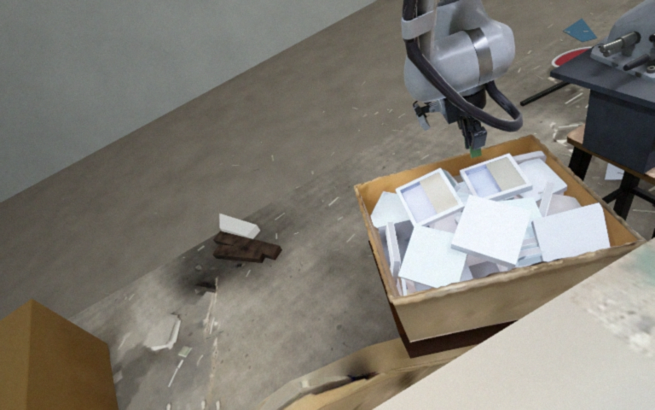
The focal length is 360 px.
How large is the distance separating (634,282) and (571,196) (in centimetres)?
47.9

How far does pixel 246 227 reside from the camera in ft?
6.731

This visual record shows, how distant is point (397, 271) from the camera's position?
810mm

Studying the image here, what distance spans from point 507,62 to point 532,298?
45.8 centimetres

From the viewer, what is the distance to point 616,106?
0.707 m

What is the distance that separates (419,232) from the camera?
80.2 centimetres

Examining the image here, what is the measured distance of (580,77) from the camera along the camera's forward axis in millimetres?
693

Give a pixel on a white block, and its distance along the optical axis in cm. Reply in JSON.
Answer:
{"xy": [226, 226], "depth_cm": 212.1}

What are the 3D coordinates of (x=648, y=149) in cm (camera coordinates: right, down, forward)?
(61.3, -10.7, 69.3)

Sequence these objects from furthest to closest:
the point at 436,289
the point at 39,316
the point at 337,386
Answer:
1. the point at 39,316
2. the point at 337,386
3. the point at 436,289

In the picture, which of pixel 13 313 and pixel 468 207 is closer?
pixel 468 207

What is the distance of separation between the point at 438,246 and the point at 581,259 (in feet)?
0.819

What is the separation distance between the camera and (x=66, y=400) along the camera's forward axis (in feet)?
4.337

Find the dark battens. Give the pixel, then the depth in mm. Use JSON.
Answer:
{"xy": [256, 249], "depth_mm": 1909}

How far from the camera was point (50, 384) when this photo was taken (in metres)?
1.309

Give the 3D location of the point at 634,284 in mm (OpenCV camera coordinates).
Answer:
(336, 86, 396)

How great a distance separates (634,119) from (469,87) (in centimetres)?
34.5

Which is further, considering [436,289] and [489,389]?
[436,289]

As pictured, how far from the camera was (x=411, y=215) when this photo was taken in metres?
0.854
